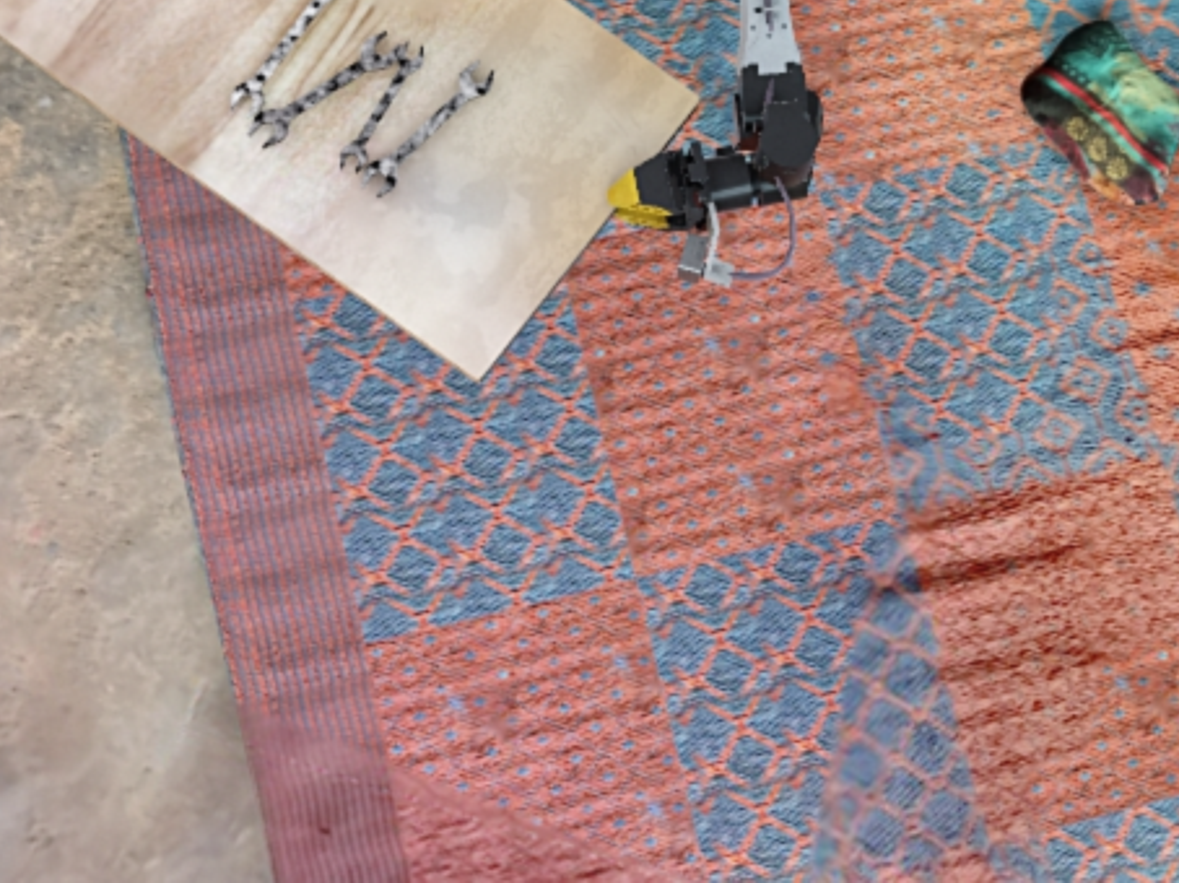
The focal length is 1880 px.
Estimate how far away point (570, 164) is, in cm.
189.7
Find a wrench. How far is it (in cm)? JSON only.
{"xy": [362, 136], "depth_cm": 187.0}
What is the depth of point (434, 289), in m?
1.850
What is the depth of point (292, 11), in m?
1.892
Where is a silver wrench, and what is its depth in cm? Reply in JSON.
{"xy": [388, 172], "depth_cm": 186.3}
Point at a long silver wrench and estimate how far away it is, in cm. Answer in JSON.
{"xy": [367, 63], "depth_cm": 188.4}
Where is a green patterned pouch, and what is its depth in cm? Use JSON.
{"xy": [1133, 112], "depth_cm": 228.4}
